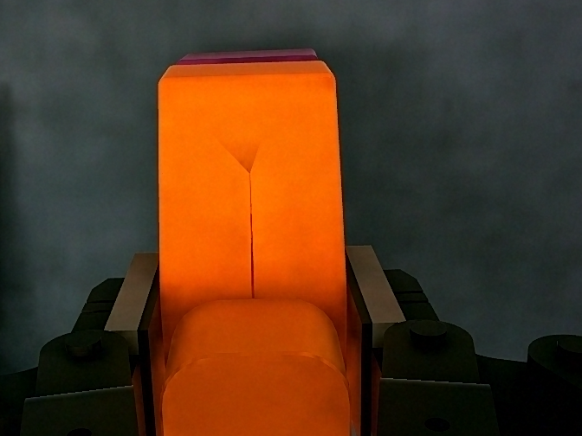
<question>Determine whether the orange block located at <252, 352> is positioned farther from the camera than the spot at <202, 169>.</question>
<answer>no</answer>
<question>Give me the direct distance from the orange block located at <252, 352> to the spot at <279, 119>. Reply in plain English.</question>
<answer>Taking depth into account, the orange block located at <252, 352> and the spot at <279, 119> are 1.7 in apart.</answer>
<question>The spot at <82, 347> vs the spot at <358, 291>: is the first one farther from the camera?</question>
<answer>no</answer>
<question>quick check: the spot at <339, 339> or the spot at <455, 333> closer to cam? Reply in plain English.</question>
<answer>Of the spot at <339, 339> and the spot at <455, 333>, nearest the camera position is the spot at <455, 333>.</answer>
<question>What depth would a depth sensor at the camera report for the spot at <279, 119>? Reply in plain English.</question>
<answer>The spot at <279, 119> has a depth from the camera of 5.5 in.</answer>
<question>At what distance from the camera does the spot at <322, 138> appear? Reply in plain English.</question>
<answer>Relative to the camera, the spot at <322, 138> sits at a depth of 5.5 in.</answer>
